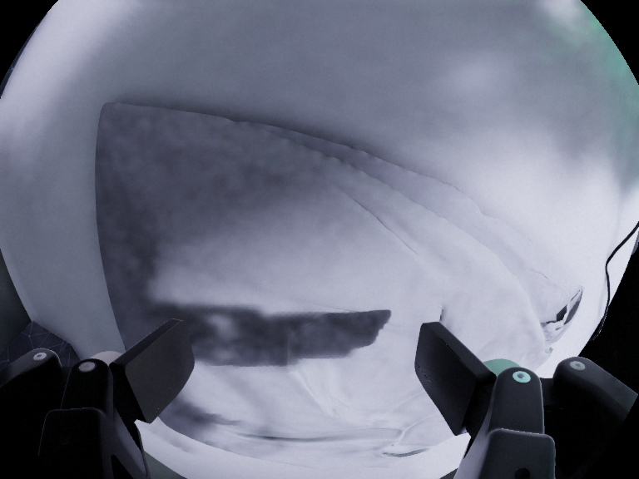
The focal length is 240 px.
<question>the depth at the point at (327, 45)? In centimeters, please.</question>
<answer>7.5 centimeters.</answer>
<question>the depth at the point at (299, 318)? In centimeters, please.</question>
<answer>9.8 centimeters.</answer>
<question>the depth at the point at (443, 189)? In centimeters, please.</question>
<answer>8.8 centimeters.</answer>
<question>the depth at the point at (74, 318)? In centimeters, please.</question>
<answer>13.7 centimeters.</answer>
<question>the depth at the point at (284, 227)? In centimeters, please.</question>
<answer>8.3 centimeters.</answer>
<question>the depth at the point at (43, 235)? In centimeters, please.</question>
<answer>10.5 centimeters.</answer>
